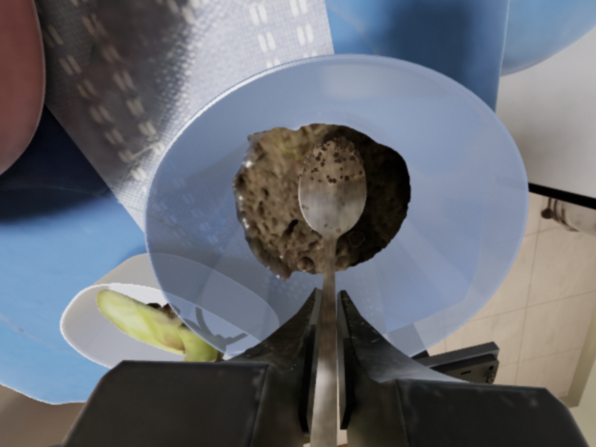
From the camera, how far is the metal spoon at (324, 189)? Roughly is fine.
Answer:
Around 16 cm
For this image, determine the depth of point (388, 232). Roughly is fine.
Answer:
Around 20 cm
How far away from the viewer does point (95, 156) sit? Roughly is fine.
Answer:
Around 18 cm
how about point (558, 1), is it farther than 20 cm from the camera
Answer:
Yes
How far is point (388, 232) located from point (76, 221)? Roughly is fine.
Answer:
Around 24 cm
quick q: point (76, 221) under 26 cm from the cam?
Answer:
Yes
